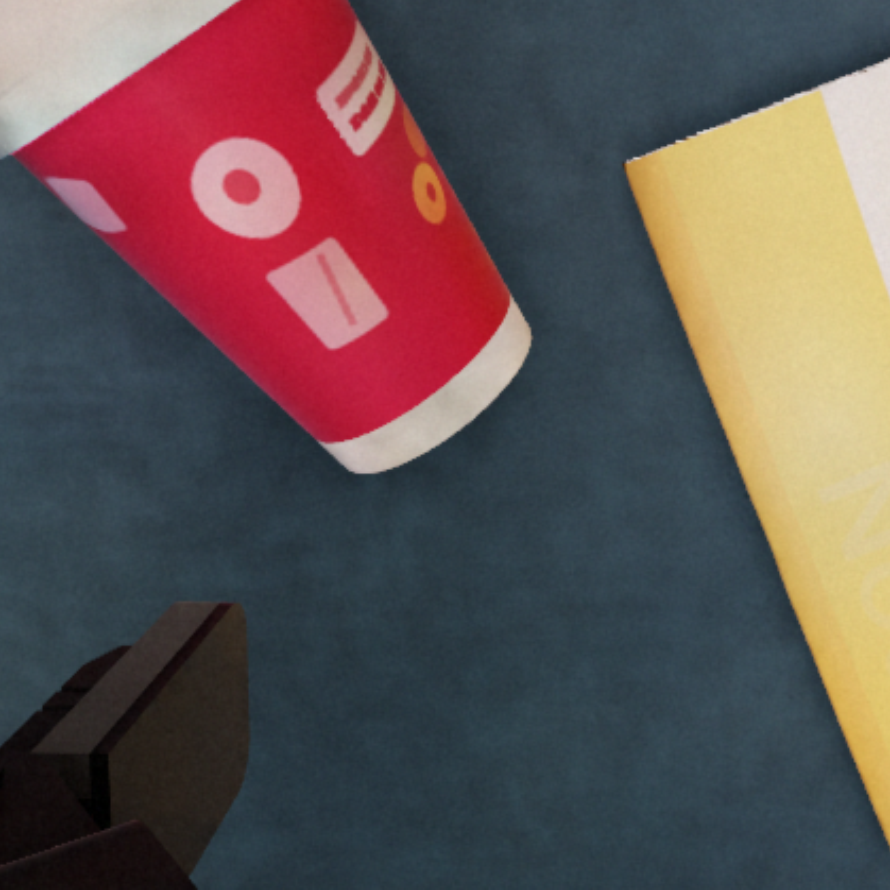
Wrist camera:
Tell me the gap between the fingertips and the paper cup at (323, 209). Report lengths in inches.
4.8
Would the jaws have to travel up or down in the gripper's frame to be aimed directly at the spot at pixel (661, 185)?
up
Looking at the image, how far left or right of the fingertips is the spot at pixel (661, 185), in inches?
right by 0.3
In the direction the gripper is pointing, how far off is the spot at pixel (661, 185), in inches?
6.2
